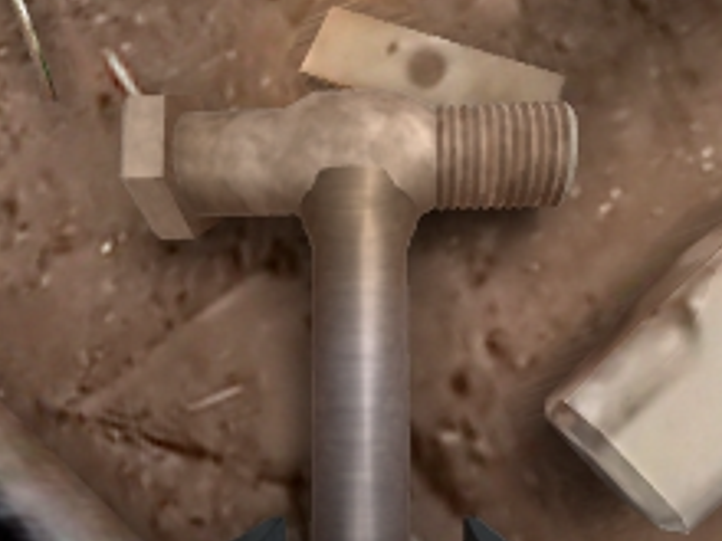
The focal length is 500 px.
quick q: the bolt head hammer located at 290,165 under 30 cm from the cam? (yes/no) Yes.
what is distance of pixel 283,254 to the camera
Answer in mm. 150 mm.
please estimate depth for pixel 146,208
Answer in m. 0.129 m.
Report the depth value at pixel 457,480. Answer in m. 0.128 m.
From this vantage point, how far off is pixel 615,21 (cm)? 15.0 cm.
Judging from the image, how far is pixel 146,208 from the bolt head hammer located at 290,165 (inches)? 1.5 in.
